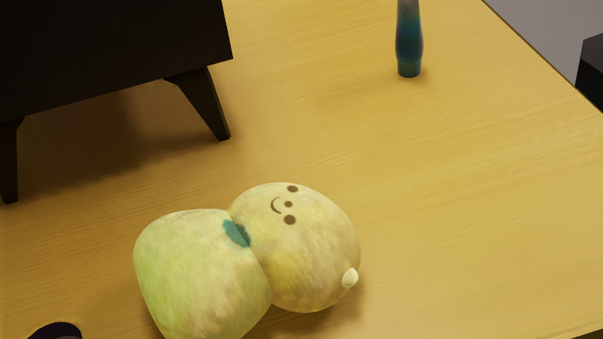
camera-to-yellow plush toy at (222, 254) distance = 58.8 centimeters.
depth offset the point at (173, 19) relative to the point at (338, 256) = 10.8 centimeters.
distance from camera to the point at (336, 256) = 60.6 centimeters.
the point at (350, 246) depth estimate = 62.0 centimeters.
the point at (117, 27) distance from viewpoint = 70.1 centimeters.
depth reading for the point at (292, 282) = 59.2 centimeters.
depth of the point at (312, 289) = 59.6 centimeters.
